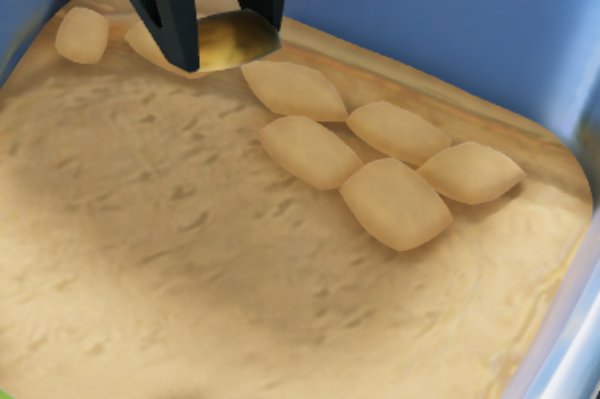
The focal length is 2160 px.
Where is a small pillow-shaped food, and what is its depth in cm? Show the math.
Location: (225, 51)
Opposite edges: (231, 11), (241, 65)
Size in the image = √((241 - 231)² + (65 - 11)²) = 55 px
Real size ≈ 1.7 cm
Distance = focal length · real size / size in the image = 2160 · 1.7 / 55 = 66.8 cm
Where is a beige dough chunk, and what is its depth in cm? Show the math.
Location: (394, 126)
Opposite edges: (387, 154), (409, 112)
Size in the image = √((409 - 387)² + (154 - 112)²) = 47 px
Real size ≈ 1.7 cm
Distance = focal length · real size / size in the image = 2160 · 1.7 / 47 = 78.1 cm
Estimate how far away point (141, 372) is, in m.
0.715
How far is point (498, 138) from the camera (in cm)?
76.5
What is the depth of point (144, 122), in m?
0.782
